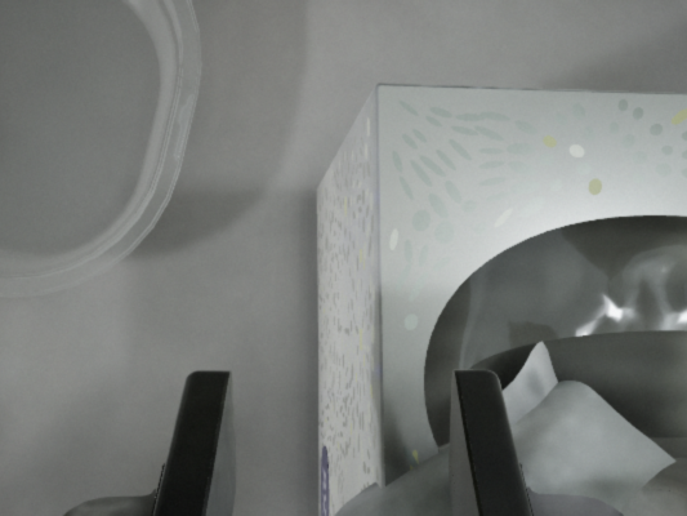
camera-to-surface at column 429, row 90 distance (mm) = 186
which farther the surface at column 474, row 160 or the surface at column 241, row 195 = surface at column 241, row 195
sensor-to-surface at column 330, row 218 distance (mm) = 270
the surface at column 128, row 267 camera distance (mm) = 305
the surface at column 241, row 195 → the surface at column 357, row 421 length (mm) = 119
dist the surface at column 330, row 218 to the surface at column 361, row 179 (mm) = 66
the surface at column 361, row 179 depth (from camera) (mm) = 204
